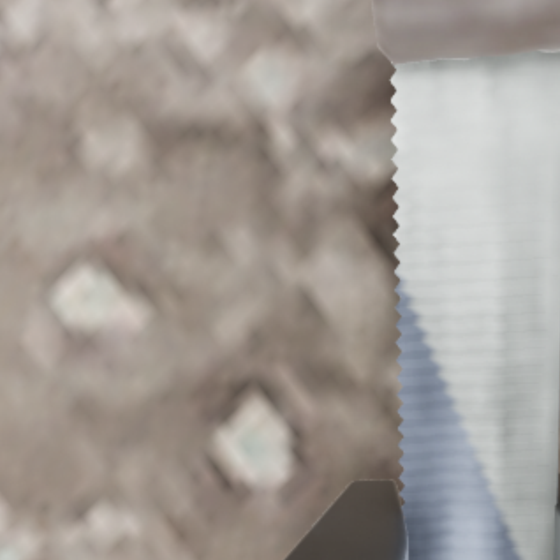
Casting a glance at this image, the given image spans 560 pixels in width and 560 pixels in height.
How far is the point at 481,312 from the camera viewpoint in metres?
0.093

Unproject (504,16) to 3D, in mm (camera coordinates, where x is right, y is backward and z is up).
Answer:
(15, -81, 18)

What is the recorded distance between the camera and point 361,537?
0.091 m

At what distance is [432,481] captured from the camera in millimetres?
97

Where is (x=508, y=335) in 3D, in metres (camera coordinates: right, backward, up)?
(0.017, -0.093, -0.004)

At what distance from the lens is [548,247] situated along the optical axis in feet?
0.298

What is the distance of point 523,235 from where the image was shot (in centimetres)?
9.1

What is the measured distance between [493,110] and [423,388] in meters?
0.022

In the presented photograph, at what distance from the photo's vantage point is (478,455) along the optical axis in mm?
97

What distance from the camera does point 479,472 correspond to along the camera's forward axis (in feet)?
0.318

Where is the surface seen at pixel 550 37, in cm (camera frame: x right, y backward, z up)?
(1.8, -8.2, 1.6)

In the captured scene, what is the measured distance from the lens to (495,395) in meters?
0.095

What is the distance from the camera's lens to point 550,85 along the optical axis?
8.7cm

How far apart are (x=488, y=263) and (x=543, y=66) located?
1.5cm
